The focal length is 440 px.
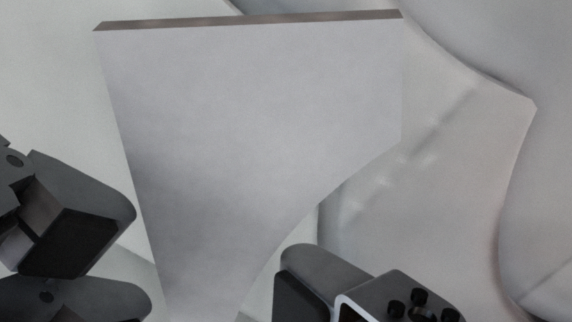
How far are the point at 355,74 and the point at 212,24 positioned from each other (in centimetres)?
3.2

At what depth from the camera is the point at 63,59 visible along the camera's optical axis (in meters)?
0.153

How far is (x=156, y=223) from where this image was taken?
0.404ft

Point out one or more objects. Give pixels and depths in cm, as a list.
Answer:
- light grey tapering offcut (260, 114): 10.1 cm

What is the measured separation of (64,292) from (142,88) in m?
0.065

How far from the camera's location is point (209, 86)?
0.317ft

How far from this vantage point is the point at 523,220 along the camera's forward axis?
229 mm

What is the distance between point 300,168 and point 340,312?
37mm

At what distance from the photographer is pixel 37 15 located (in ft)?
0.472

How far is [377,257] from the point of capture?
22.0cm

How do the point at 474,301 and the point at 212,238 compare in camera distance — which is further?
the point at 474,301

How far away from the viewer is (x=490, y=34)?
17.2cm

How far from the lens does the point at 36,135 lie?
0.174 m

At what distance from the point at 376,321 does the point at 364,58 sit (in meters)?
0.057

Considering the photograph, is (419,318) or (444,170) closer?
(419,318)

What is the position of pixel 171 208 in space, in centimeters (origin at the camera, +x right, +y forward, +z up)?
(-3.2, 11.9, -1.3)

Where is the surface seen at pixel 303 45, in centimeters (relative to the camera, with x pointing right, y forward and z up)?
(0.4, 9.0, 2.4)

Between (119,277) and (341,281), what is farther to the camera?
(119,277)
